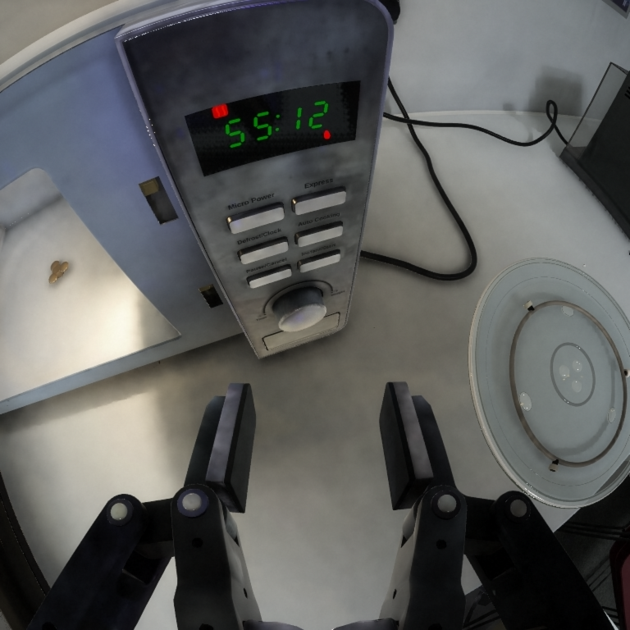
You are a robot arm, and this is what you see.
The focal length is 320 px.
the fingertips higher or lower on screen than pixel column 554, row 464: Higher.
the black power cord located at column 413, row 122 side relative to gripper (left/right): Right.
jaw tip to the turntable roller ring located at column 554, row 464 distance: 25.3 cm.
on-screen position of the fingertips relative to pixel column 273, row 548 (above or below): Above.
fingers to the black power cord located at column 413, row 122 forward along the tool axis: 39.6 cm.
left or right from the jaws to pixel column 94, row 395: Left.
